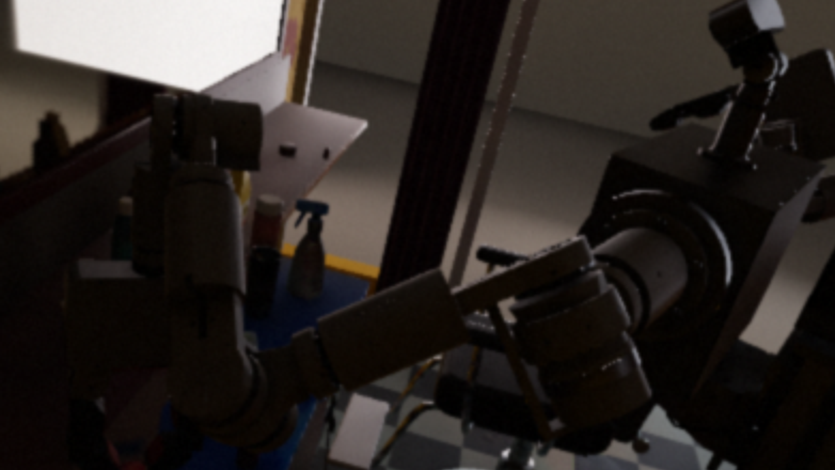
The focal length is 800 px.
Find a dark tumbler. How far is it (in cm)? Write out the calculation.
Location: (255, 306)
Endpoints: (257, 320), (266, 246)
Size in pixels = √((266 - 257)² + (320 - 246)²) = 75 px
Physical size ≈ 13.5 cm
Depth = focal length × physical size / size in pixels = 800 × 13.5 / 75 = 144.0 cm
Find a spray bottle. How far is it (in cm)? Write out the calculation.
Location: (310, 246)
Endpoints: (305, 235), (305, 298)
Size in pixels = 298 - 235 = 63 px
Physical size ≈ 12.3 cm
Depth = focal length × physical size / size in pixels = 800 × 12.3 / 63 = 156.2 cm
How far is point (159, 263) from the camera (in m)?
0.854
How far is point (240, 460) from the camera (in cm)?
108.7
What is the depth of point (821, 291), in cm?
92.6
